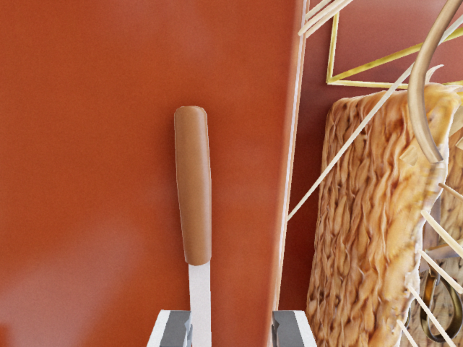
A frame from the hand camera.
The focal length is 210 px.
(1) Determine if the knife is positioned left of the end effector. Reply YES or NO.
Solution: YES
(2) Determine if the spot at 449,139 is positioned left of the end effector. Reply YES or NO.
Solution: NO
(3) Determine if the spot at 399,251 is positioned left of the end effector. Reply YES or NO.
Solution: NO
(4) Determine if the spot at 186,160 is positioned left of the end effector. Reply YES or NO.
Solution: YES
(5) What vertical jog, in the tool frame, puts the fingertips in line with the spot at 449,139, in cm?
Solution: up: 7 centimeters
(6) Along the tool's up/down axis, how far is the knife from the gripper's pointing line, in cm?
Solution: up: 3 centimeters
